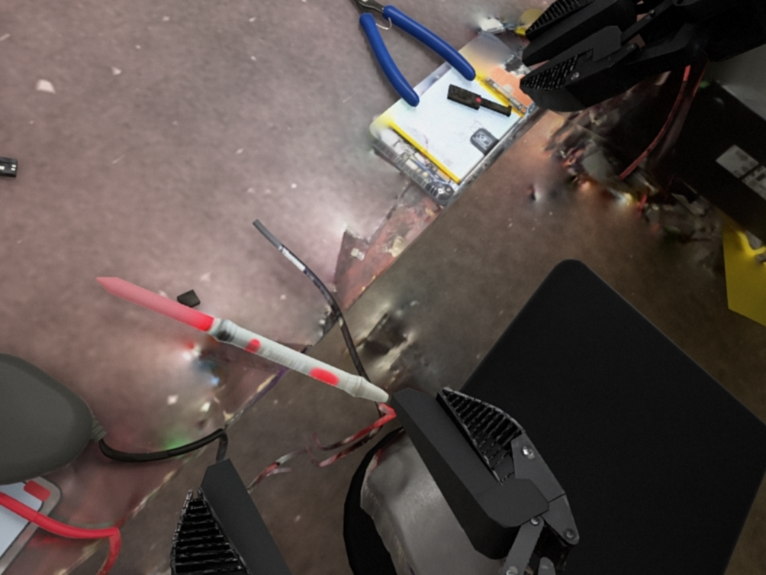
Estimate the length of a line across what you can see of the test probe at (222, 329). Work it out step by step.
Real size: about 17.4 cm
Opposite edges: (96, 278), (388, 398)
Size in pixels = sqrt((388 - 96)^2 + (398 - 278)^2) = 316 px
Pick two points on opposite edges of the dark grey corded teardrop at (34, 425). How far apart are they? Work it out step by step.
Real size: about 5.4 cm
Opposite edges: (34, 364), (34, 478)
Size in pixels = 478 - 364 = 114 px
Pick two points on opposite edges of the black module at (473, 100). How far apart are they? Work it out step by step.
Real size: about 5.2 cm
Opposite edges: (447, 91), (511, 114)
Size in pixels = sqrt((511 - 447)^2 + (114 - 91)^2) = 68 px
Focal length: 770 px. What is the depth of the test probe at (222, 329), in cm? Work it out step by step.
Distance from the camera = focal length * real size / size in pixels = 770 * 17.4 / 316 = 42.4 cm
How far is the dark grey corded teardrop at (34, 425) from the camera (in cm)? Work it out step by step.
Distance from the camera = focal length * real size / size in pixels = 770 * 5.4 / 114 = 36.5 cm
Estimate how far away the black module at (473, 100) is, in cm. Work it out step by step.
Distance from the camera = focal length * real size / size in pixels = 770 * 5.2 / 68 = 58.9 cm
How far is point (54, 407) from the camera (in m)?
0.36
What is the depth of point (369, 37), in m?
0.57
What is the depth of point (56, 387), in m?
0.37
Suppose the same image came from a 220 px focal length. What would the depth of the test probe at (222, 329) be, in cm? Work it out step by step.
Distance from the camera = focal length * real size / size in pixels = 220 * 17.4 / 316 = 12.1 cm
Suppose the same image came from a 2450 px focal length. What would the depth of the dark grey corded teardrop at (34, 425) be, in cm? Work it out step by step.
Distance from the camera = focal length * real size / size in pixels = 2450 * 5.4 / 114 = 116.1 cm
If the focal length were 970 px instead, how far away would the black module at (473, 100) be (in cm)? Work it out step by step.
Distance from the camera = focal length * real size / size in pixels = 970 * 5.2 / 68 = 74.2 cm
